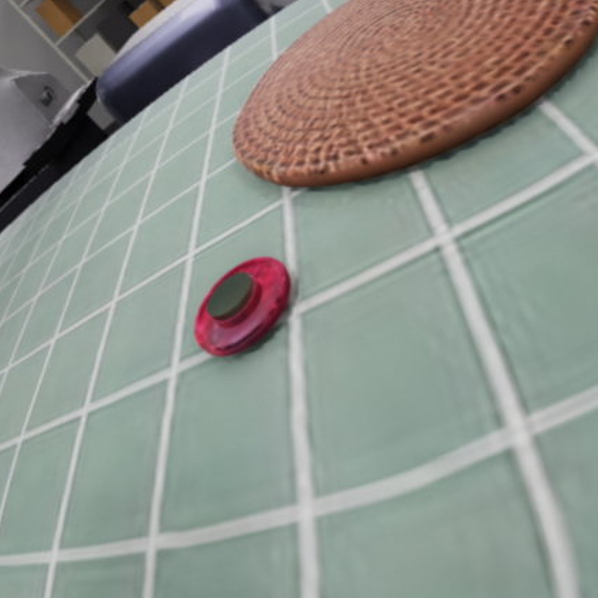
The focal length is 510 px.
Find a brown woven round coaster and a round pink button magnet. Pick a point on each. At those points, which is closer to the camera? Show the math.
Brown woven round coaster: pixel (445, 31), depth ≈ 14.9 cm
Round pink button magnet: pixel (262, 282), depth ≈ 12.8 cm
Comparison: 12.8 < 14.9
Answer: round pink button magnet
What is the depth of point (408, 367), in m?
0.09
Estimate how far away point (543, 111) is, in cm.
10.9
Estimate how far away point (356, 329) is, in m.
0.10
